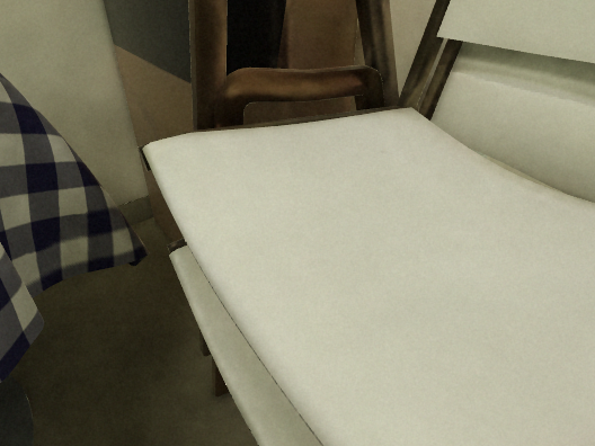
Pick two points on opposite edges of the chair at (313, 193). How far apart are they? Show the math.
True size ≈ 44.9 cm
Endpoints: (162, 193), (566, 193)
Size in the image = 566 - 162 = 404 px
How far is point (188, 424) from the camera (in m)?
0.765
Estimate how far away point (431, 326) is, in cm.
24.1
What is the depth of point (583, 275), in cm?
29.2
